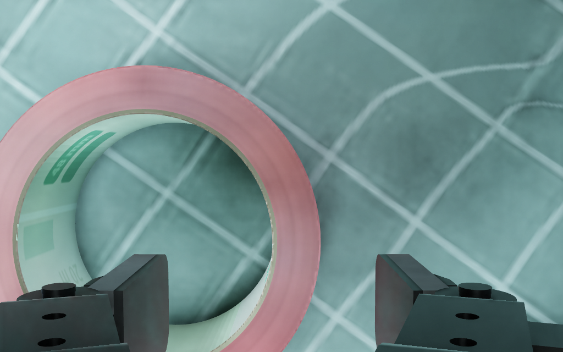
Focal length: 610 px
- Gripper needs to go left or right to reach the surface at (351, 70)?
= right
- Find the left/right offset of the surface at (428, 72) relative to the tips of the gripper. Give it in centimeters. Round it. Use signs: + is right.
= 5
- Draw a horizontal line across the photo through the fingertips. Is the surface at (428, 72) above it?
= yes
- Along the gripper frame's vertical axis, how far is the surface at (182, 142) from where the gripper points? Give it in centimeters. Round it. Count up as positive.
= 4
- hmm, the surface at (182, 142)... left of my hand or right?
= left
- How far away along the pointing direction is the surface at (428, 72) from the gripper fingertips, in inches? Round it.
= 3
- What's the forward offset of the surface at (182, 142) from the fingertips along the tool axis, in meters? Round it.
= 0.09
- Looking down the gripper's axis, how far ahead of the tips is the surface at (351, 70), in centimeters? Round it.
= 9
